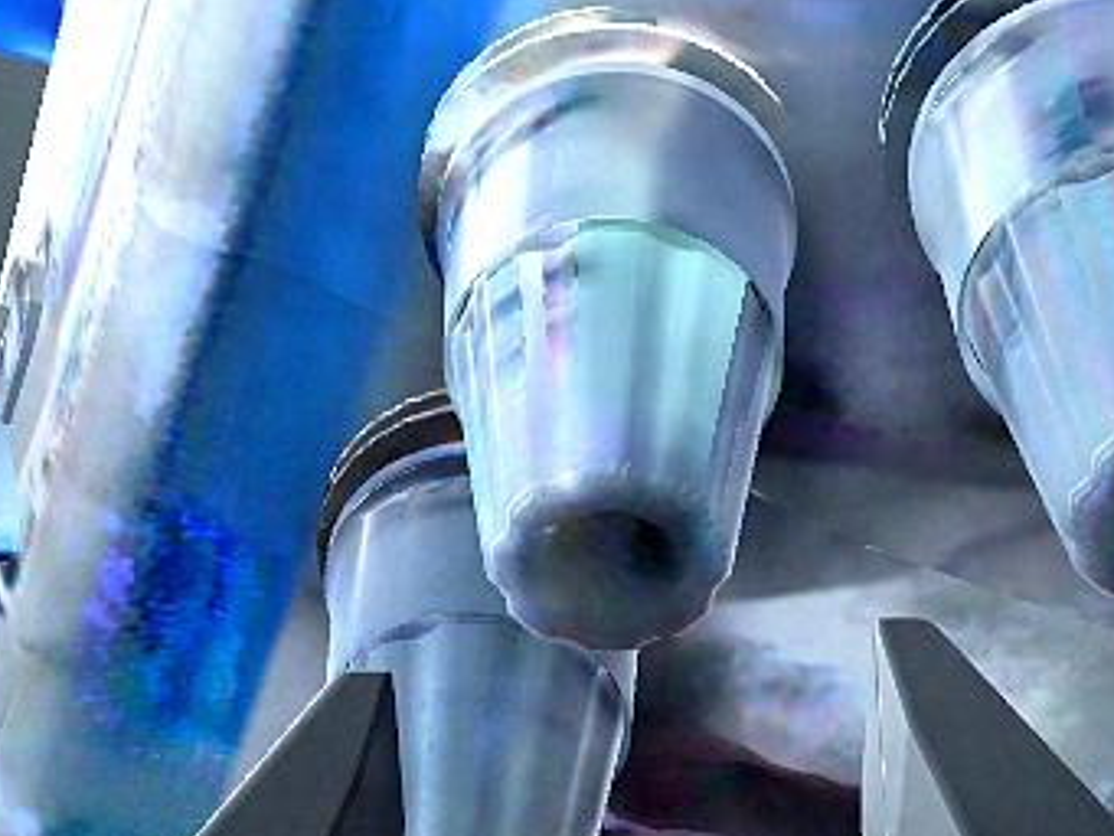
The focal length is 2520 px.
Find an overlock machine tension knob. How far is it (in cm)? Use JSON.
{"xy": [641, 435], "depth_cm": 14.9}
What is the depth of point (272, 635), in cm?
21.6
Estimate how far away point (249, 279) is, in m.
0.195
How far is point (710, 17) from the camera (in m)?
0.175
